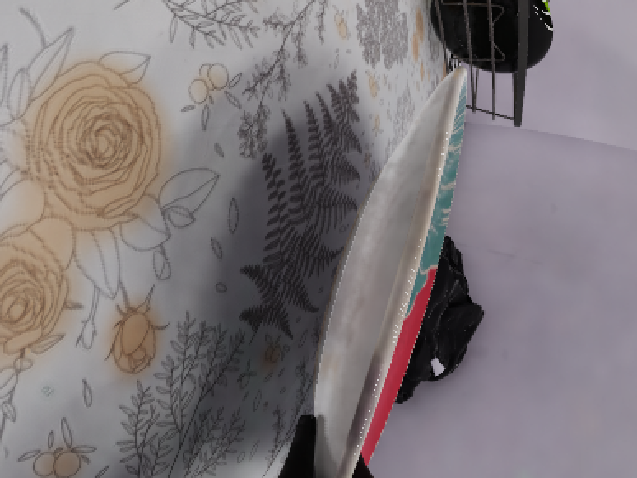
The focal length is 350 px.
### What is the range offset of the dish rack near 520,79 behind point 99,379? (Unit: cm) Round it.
25

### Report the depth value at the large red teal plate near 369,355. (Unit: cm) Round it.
6

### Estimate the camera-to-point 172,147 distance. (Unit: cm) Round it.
9

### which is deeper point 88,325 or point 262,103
point 262,103

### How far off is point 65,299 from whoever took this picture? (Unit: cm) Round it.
7

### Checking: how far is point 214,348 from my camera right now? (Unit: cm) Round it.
12

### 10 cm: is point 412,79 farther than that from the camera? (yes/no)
yes

